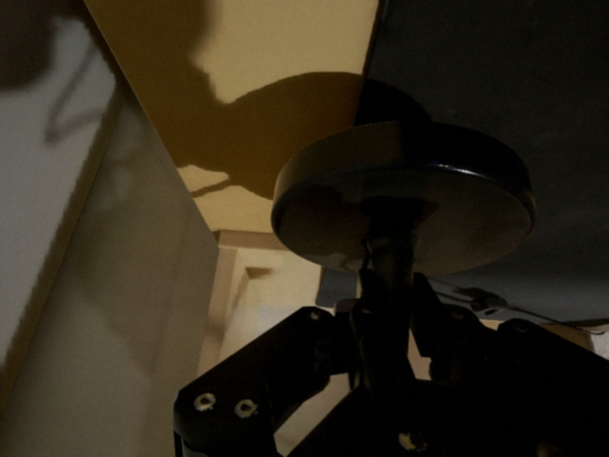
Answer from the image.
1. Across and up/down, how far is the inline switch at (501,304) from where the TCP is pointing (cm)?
Right 15.4 cm / down 10.7 cm.
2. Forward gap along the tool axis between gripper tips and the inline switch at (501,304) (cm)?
About 18.7 cm.
